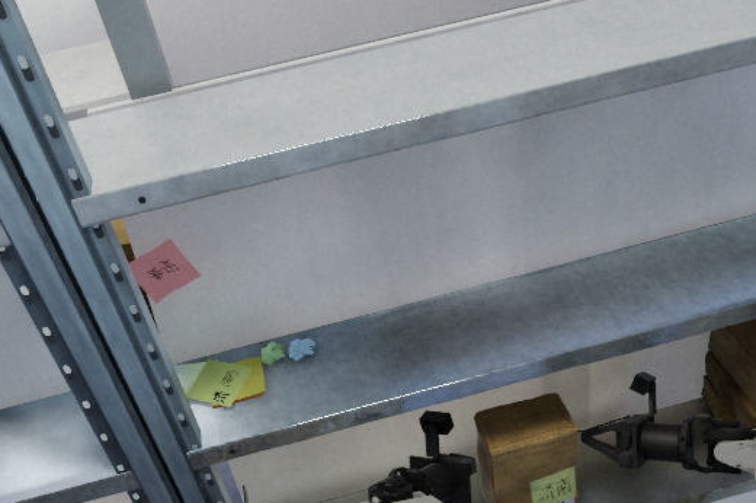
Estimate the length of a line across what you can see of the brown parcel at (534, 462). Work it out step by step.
Actual size ≈ 16.2 cm
Endpoints: (481, 476), (578, 452)
Size in the image = √((578 − 481)² + (476 − 452)²) = 100 px
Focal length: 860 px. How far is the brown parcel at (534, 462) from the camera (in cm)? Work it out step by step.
Distance = focal length × actual size / size in the image = 860 × 16.2 / 100 = 139.3 cm
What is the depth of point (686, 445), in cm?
126.6
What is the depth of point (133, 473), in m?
1.12
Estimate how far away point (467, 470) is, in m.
1.24
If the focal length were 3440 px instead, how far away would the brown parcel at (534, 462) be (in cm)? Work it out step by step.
Distance = focal length × actual size / size in the image = 3440 × 16.2 / 100 = 557.3 cm
